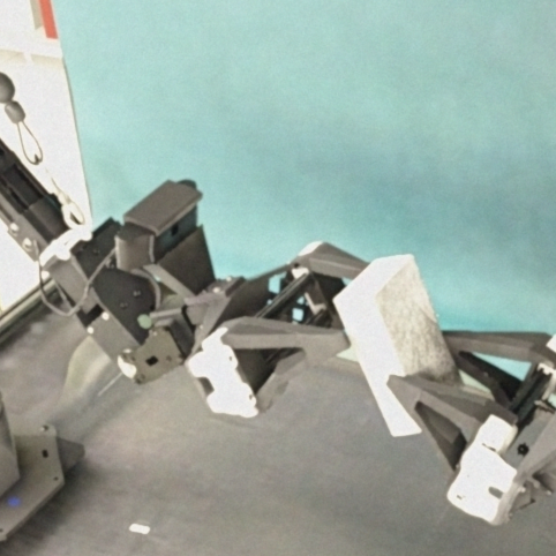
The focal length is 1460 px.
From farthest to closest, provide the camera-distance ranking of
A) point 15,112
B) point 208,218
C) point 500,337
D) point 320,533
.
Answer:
point 208,218, point 320,533, point 15,112, point 500,337

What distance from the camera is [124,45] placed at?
1.51m

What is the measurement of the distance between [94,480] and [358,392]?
0.28 metres

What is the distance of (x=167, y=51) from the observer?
148.0 centimetres

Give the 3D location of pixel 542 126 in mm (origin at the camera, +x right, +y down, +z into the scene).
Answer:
(233, -133, 1295)

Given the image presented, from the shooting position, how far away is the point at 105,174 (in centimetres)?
161.6

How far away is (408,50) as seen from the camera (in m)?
1.33

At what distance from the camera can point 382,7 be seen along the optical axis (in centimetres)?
132.2

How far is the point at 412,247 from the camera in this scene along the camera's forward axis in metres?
1.43

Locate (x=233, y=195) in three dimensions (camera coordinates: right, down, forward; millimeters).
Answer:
(-46, -86, 1529)

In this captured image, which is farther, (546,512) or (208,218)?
(208,218)

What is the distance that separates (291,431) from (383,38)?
0.38 metres

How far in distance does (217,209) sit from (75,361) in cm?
22.1

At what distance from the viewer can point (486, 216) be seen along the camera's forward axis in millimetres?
1373

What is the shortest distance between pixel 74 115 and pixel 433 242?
0.45m

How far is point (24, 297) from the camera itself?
1.62 m

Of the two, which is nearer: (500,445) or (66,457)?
(500,445)
